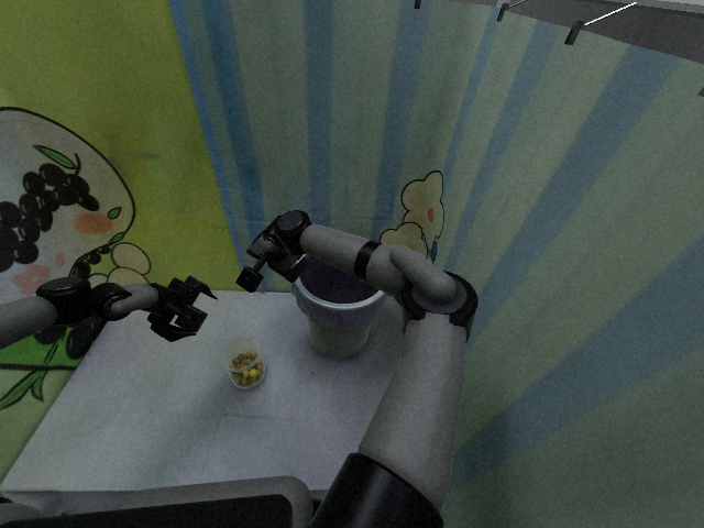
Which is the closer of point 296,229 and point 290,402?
point 296,229

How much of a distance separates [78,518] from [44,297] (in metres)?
0.413

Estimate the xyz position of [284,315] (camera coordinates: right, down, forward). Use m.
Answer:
(-0.240, 0.181, 1.069)

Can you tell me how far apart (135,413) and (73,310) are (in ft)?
1.617

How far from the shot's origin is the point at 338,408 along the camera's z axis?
33.71 inches

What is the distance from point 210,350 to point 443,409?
882mm

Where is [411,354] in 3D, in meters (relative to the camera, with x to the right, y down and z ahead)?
(0.061, 0.092, 0.307)

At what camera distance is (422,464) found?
23.0 cm

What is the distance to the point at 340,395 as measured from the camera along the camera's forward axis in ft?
2.897

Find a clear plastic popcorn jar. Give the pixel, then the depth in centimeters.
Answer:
(248, 381), 84.4 centimeters

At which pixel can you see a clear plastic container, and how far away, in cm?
[245,359], 81.5 cm

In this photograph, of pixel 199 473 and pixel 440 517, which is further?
pixel 199 473

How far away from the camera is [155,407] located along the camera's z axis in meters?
0.825

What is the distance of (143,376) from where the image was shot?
88.2cm

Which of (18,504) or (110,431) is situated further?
(110,431)

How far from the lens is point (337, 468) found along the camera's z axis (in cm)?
75.5

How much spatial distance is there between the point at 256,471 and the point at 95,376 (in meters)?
0.557

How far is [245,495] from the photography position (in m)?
0.296

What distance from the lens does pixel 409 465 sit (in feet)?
0.748
